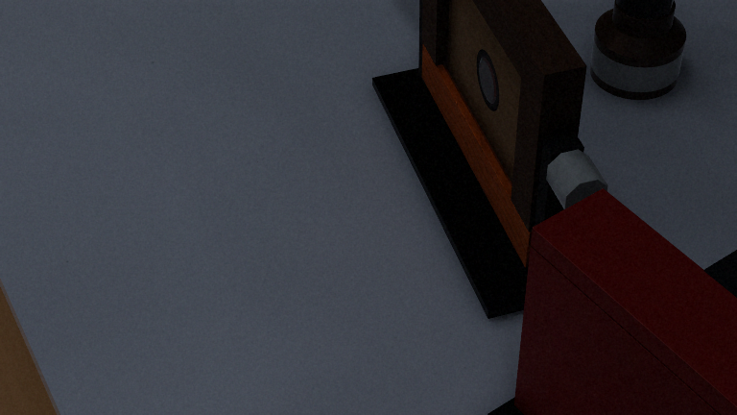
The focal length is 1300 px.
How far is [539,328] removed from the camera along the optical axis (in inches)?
21.29

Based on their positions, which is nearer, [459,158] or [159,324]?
[159,324]

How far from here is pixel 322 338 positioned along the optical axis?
0.63 m

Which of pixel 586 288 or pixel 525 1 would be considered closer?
pixel 586 288

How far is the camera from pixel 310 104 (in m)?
0.75

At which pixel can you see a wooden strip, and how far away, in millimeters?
(450, 101), 703 millimeters

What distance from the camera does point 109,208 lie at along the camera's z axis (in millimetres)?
694

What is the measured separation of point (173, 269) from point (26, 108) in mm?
163

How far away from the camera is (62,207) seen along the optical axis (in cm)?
69.5

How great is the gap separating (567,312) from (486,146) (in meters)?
0.17

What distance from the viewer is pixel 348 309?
0.64m

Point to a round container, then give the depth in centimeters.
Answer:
(637,66), 73.3 centimeters

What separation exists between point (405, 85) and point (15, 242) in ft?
0.78

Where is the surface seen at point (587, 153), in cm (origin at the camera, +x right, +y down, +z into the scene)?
(12.2, -3.0, 71.9)

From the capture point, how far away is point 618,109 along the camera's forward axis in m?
0.75

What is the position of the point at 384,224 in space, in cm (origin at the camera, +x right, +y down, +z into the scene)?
(0.8, 0.9, 68.2)

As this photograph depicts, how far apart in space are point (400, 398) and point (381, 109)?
208mm

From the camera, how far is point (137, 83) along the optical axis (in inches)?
30.30

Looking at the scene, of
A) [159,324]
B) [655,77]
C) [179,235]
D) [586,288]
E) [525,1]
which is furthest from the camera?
[655,77]
